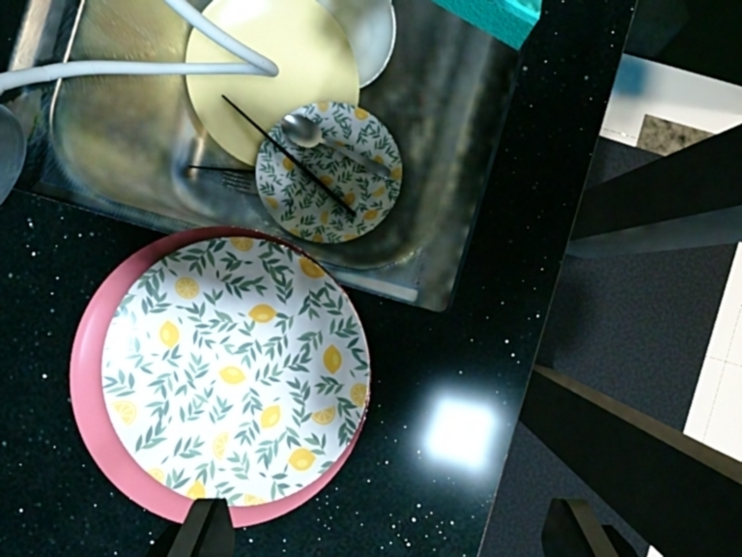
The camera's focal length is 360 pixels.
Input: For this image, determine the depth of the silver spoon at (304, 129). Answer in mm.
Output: 510 mm.
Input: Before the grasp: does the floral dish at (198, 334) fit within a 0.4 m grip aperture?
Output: Yes.
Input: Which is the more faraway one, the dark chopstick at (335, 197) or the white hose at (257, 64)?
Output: The dark chopstick.
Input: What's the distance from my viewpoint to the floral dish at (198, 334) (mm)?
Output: 280 mm.
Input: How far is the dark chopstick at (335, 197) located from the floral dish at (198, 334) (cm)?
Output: 28.4 cm.
